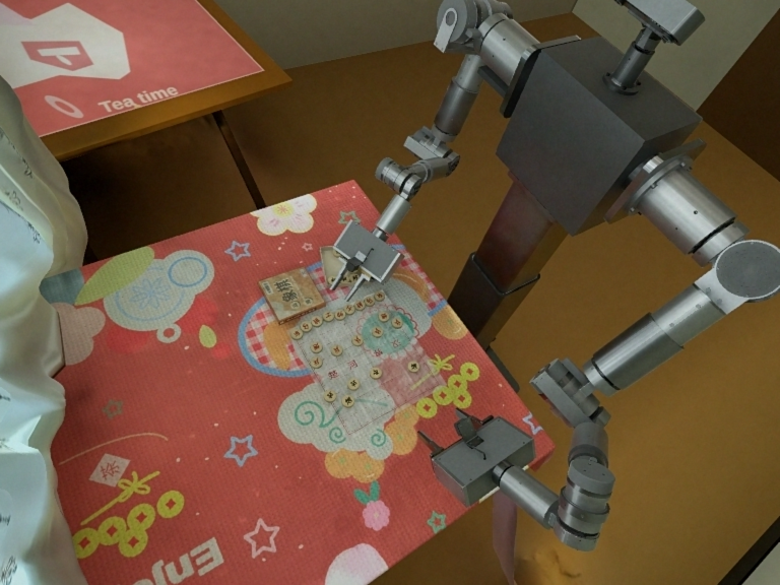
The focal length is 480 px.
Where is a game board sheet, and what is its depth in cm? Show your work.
Location: (397, 356)
Edges: (316, 386), (412, 332)
Apparent span = √((412 − 316)² + (386 − 332)²) = 110 px
Physical span ≈ 26.9 cm
Distance = focal length × physical span / apparent span = 480 × 26.9 / 110 = 117.4 cm
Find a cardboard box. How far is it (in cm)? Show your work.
Location: (304, 298)
Edges: (268, 303), (314, 284)
Apparent span = √((314 − 268)² + (303 − 284)²) = 50 px
Physical span ≈ 12.4 cm
Distance = focal length × physical span / apparent span = 480 × 12.4 / 50 = 119.0 cm
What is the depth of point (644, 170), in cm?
82.7
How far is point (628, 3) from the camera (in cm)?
75.7
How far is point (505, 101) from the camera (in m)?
1.035
